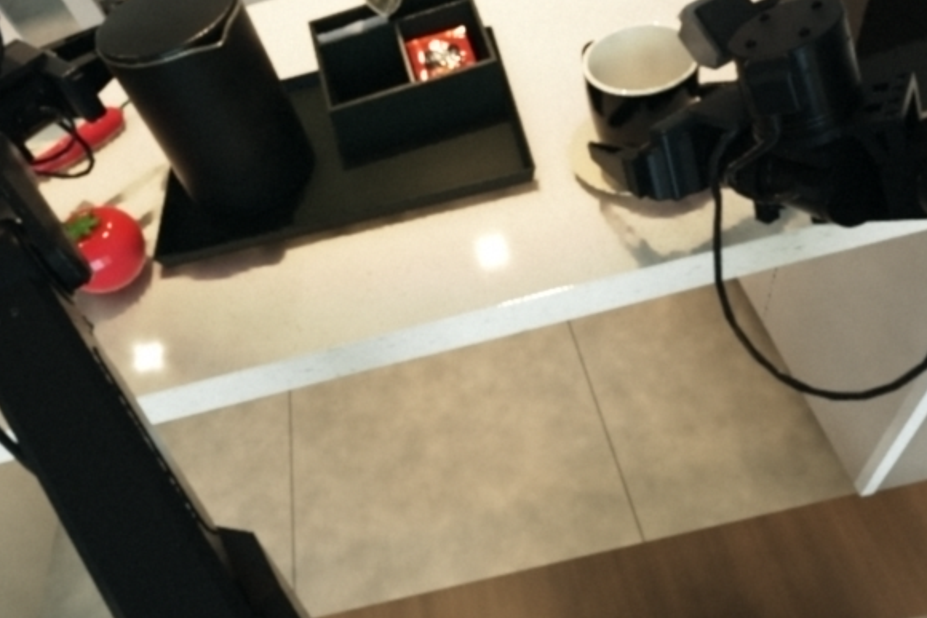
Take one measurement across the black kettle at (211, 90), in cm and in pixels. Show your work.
Physical size ≈ 11.9 cm
Opposite edges: (143, 122), (271, 62)
Apparent size = √((271 − 143)² + (122 − 62)²) = 141 px
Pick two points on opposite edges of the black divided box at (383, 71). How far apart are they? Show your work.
Physical size ≈ 16.4 cm
Opposite edges: (322, 91), (488, 39)
Apparent size = √((488 − 322)² + (91 − 39)²) = 174 px
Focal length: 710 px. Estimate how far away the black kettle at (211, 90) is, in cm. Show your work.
Depth = focal length × physical size / apparent size = 710 × 11.9 / 141 = 59.9 cm
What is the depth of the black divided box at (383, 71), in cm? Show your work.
Depth = focal length × physical size / apparent size = 710 × 16.4 / 174 = 66.9 cm
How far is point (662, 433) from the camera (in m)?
1.286
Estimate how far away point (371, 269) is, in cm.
60.9
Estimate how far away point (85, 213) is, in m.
0.636
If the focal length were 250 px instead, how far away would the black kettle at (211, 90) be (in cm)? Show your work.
Depth = focal length × physical size / apparent size = 250 × 11.9 / 141 = 21.1 cm
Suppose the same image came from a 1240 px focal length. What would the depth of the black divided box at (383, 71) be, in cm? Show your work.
Depth = focal length × physical size / apparent size = 1240 × 16.4 / 174 = 116.9 cm
